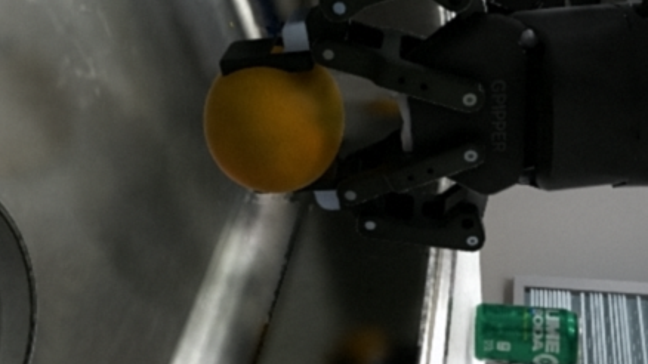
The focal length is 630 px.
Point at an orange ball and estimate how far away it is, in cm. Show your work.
Location: (275, 119)
Endpoints: (204, 134), (344, 124)
Size in pixels = √((344 - 204)² + (134 - 124)²) = 140 px
Actual size ≈ 5.7 cm
Depth = focal length · actual size / size in pixels = 630 · 5.7 / 140 = 25.6 cm
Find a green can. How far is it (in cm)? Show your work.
Location: (503, 342)
Endpoints: (469, 331), (581, 339)
Size in pixels = √((581 - 469)² + (339 - 331)²) = 112 px
Actual size ≈ 10.6 cm
Depth = focal length · actual size / size in pixels = 630 · 10.6 / 112 = 59.6 cm
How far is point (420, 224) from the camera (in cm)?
28.5
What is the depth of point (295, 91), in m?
0.244
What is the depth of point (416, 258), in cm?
38.2
